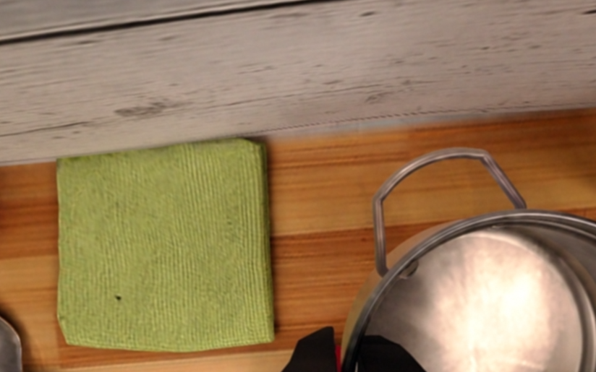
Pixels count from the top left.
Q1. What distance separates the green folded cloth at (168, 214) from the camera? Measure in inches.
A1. 6.6 in

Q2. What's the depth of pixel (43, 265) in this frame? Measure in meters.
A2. 0.183 m

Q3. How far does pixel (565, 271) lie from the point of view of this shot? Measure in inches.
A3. 4.0 in

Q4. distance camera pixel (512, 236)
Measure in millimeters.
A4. 103 mm

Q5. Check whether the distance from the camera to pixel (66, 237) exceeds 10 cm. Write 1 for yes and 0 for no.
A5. 1

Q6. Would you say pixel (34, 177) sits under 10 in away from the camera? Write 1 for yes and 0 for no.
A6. 1

